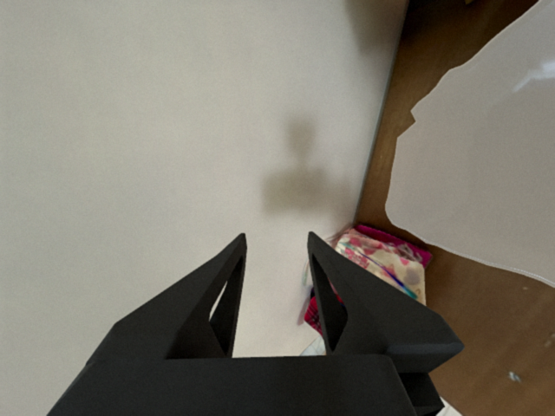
Nearer to camera: pixel 443,361, or pixel 338,258?
pixel 443,361
farther from camera: pixel 470,48 than pixel 212,334? (yes/no)
yes
which one closer to camera, pixel 330,345 or pixel 479,301?
pixel 330,345
Can you estimate how far pixel 443,361 is from pixel 330,345? Use cm. A rough figure will do. Don't use digits.
five centimetres
Please give distance of pixel 486,296 from pixel 338,258. Use cm. A rough figure will do. Don't use digits.
forty-nine centimetres
Please determine how far apart pixel 470,48 and pixel 479,301 are. Use cm. A rough figure will do. Don't use digits.
forty-eight centimetres
